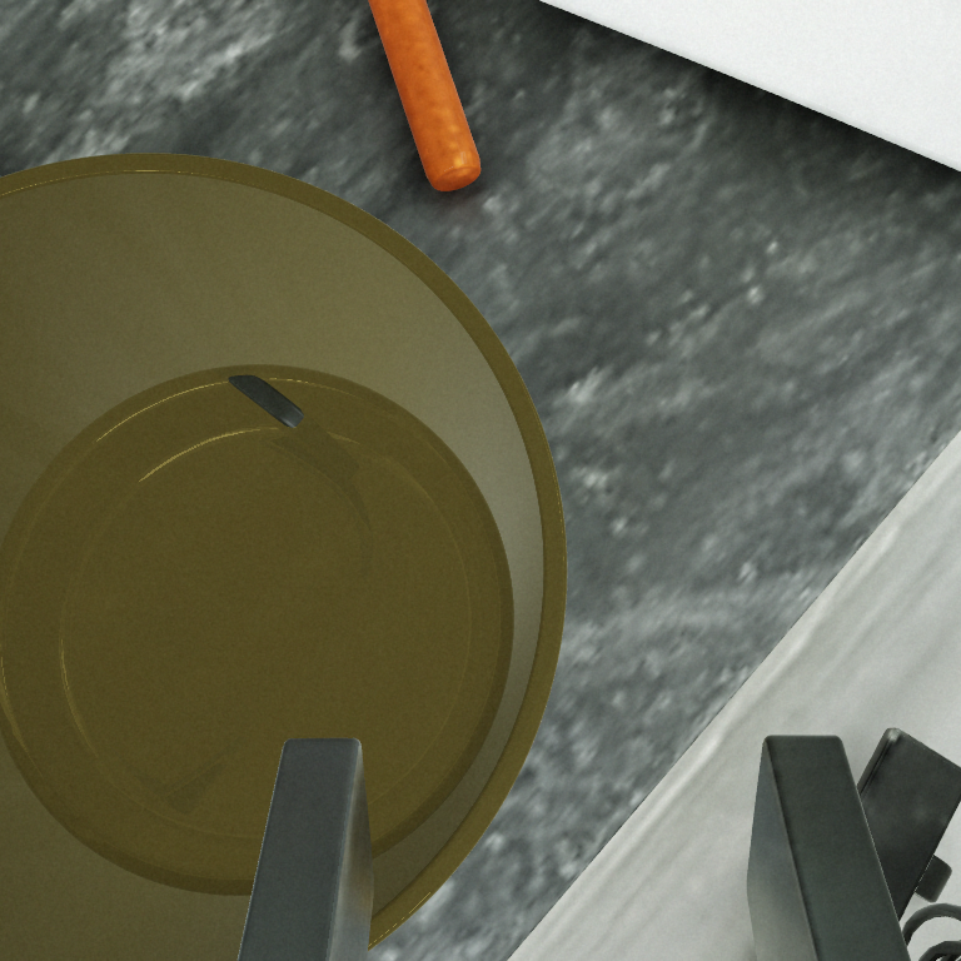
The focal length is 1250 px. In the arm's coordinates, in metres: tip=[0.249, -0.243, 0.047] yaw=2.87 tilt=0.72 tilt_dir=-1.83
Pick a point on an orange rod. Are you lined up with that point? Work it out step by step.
Orange rod: at (436, 96)
Spot straight below the gripper: (537, 767)
Offset right in the image ≈ -0.022 m
Offset up in the image ≈ 0.137 m
Image right, in the arm's axes = (cos(yaw), sin(yaw)) = (cos(2.87), sin(2.87)) = (-0.963, 0.268)
Image up, in the arm's axes = (-sin(yaw), cos(yaw)) = (-0.268, -0.963)
Move = offset right * image right + offset up * image up = -0.022 * (-0.963, 0.268) + 0.137 * (-0.268, -0.963) = (-0.016, -0.138) m
Goal = tip + move = (0.249, -0.243) + (-0.016, -0.138) = (0.233, -0.381) m
Length of the move = sqrt((-0.016)^2 + (-0.138)^2) = 0.139 m
Lined up (within 0.02 m)? 0.139 >= 0.02, so no
